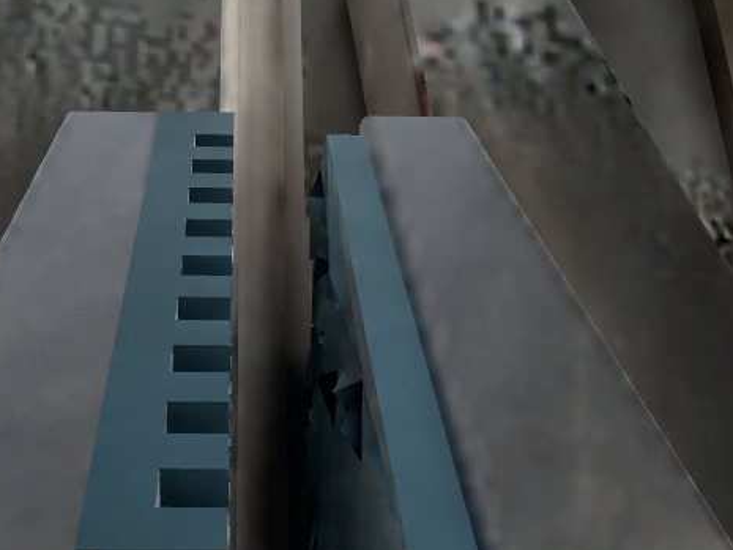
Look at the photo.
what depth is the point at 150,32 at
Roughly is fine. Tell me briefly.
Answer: The distance between the lens and the point at 150,32 is 16 cm.
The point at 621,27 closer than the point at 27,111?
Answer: no
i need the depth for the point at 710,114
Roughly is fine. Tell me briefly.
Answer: Measured from the camera, the point at 710,114 is 18 cm away.
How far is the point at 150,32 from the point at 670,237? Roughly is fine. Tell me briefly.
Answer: From the point at 150,32 to the point at 670,237 it is 7 cm.
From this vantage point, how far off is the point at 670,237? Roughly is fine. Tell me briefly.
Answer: In this image, the depth of the point at 670,237 is roughly 14 cm.
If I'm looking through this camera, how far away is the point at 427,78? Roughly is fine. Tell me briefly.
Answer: The point at 427,78 lies at roughly 14 cm from the camera.
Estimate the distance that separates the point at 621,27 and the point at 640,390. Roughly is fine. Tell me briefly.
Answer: distance from the point at 621,27 to the point at 640,390 is roughly 7 cm
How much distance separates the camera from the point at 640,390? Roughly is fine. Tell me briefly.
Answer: From where the picture was taken, the point at 640,390 is about 13 cm away.
